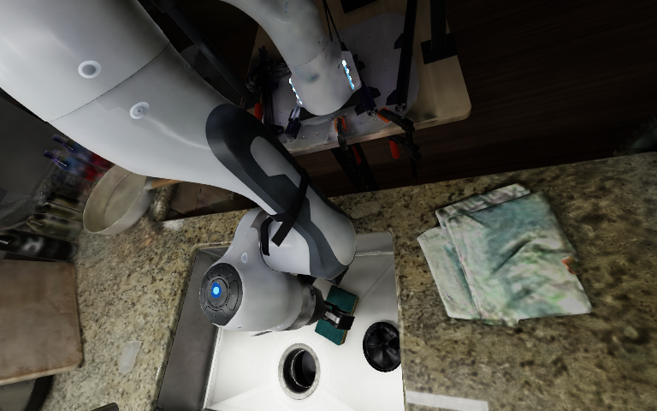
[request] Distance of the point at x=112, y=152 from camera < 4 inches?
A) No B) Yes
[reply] A
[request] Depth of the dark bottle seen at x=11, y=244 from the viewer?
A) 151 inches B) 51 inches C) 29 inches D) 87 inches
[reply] C
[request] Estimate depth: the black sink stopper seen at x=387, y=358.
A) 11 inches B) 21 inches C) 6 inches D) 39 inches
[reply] B
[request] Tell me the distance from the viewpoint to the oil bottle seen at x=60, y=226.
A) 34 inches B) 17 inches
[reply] A
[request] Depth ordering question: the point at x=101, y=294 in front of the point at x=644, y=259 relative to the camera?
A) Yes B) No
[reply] B
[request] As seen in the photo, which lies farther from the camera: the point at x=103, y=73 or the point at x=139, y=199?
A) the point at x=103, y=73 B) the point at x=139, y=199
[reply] B
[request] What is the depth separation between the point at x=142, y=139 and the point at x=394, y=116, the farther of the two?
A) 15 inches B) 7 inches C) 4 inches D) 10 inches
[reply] A
